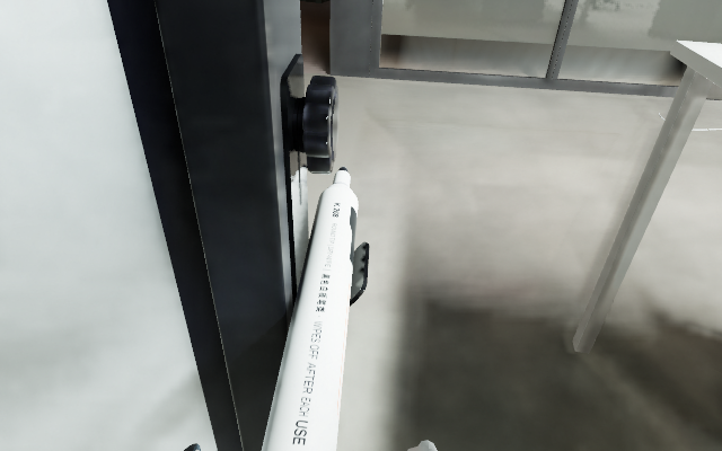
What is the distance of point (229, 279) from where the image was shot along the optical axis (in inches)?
4.71

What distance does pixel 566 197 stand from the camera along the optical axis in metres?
1.896

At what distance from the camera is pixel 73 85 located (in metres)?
0.108

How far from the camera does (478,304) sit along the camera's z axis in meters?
1.347

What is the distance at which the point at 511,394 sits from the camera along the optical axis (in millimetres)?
1097

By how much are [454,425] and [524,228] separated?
2.915 ft

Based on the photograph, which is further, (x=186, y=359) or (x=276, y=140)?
(x=186, y=359)

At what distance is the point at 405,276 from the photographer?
4.723ft

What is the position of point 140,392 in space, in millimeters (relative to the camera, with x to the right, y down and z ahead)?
(-84, 64, 177)

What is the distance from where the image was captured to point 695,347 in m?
1.241

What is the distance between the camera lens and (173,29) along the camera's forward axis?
85 mm

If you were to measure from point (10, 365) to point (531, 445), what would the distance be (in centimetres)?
104.4

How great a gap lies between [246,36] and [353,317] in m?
1.235

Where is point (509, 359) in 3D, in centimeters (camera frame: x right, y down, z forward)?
(37.9, 34.1, 118.4)

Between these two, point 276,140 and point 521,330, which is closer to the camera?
point 276,140

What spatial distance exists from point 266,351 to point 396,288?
127.5 cm

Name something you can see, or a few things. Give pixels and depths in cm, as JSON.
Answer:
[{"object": "marker pen", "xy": [313, 381], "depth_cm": 10.1}]

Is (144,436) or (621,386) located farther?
(621,386)
